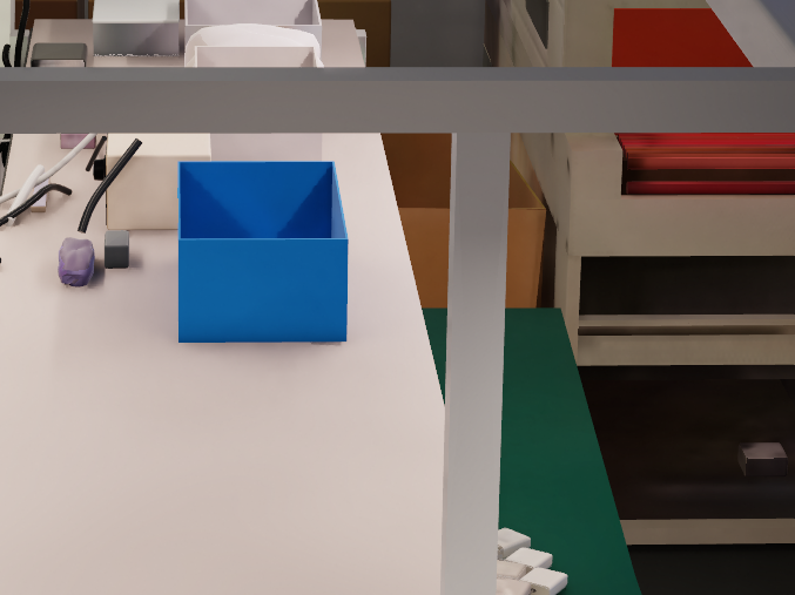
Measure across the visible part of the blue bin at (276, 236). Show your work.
Real size ≈ 16.0 cm
Edges: (178, 251), (348, 251)
Apparent size = 348 - 178 = 170 px
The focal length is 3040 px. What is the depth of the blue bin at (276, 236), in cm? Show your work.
Depth = focal length × real size / apparent size = 3040 × 16.0 / 170 = 286.1 cm
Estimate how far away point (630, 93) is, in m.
1.69
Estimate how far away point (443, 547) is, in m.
1.79
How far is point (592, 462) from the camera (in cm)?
374.4
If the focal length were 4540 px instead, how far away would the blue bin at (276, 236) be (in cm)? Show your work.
Depth = focal length × real size / apparent size = 4540 × 16.0 / 170 = 427.3 cm
